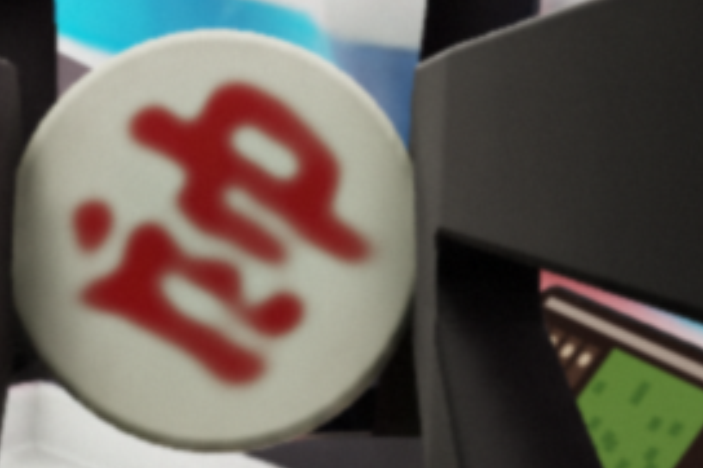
the red general at <220, 205> width, estimated ... 2.5 cm.
depth to the red general at <220, 205> ... 9.0 cm.
